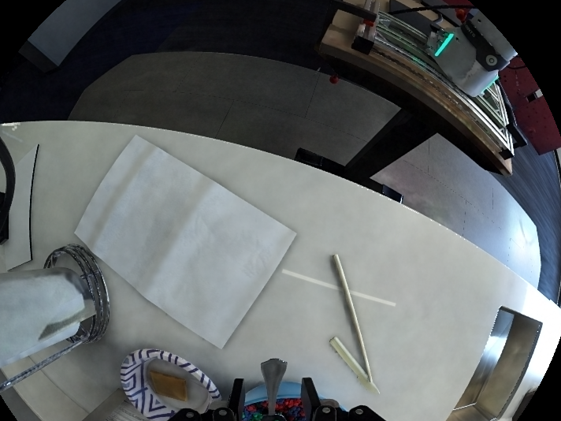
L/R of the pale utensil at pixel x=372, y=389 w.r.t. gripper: Right
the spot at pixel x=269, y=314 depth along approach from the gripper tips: 108 mm
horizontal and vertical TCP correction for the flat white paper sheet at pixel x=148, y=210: 160 mm left and 155 mm up
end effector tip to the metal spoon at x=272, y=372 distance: 22 mm
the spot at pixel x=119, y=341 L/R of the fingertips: Left
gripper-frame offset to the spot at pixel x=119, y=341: 227 mm left, 38 mm down and 108 mm forward
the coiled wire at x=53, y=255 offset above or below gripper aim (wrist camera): 88 mm up
